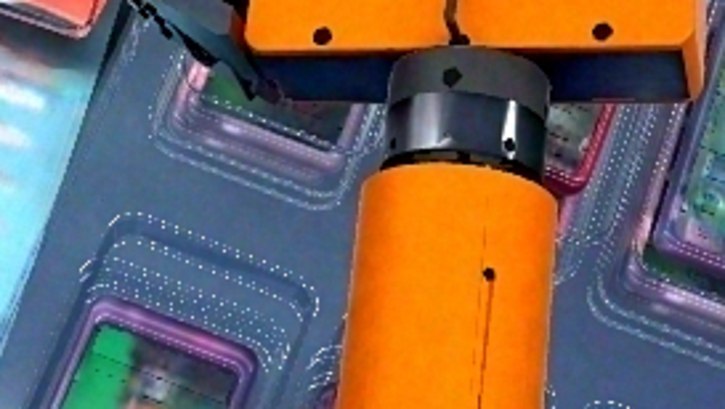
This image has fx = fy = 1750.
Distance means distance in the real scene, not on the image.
Q1. So how far is the spot at (471, 200) from the spot at (373, 78)? Round it. Reply in plain English.
A1. Around 6 cm, point to point.

Q2. What's the as-the-crow-flies distance from the spot at (415, 65) to the spot at (556, 83)? Round it. Reply in plain English.
A2. They're about 4 cm apart.

Q3. Camera-to-spot at (500, 41) range? Round it. Reply in plain English.
A3. Maybe 45 cm.

